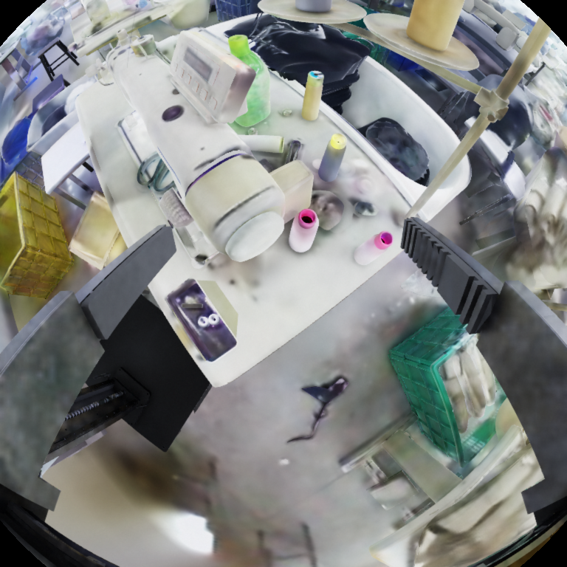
**Question:** Please tell me the depth of the thread stand at column 492, row 102 as seen from the camera. Reply in plain English.
**Answer:** Estimated at 0.150 metres.

**Question:** Please tell me the depth of the pink spool at column 303, row 240 as seen from the camera. Reply in plain English.
**Answer:** Estimated at 0.377 metres.

**Question:** Please tell me the depth of point column 114, row 379 as seen from the camera. Reply in plain English.
**Answer:** Estimated at 0.764 metres.

**Question:** Please tell me the depth of the white sewing machine at column 224, row 167 as seen from the camera. Reply in plain English.
**Answer:** Estimated at 0.242 metres.

**Question:** Please tell me the depth of point column 442, row 147 as seen from the camera. Reply in plain English.
**Answer:** Estimated at 0.564 metres.

**Question:** Please tell me the depth of point column 367, row 260 as seen from the camera. Reply in plain English.
**Answer:** Estimated at 0.408 metres.

**Question:** Work out how far point column 114, row 379 is from the thread stand at column 492, row 102. Reply in plain English.
**Answer:** Around 1.184 metres, point to point.

